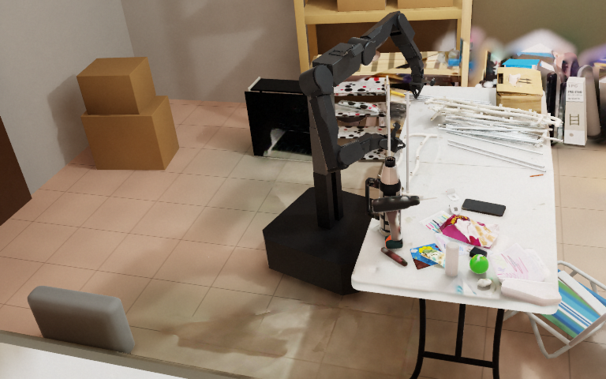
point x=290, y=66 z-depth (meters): 5.23
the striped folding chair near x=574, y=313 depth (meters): 2.80
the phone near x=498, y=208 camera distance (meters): 2.64
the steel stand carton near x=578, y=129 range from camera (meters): 4.35
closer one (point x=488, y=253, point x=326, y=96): point x=488, y=253
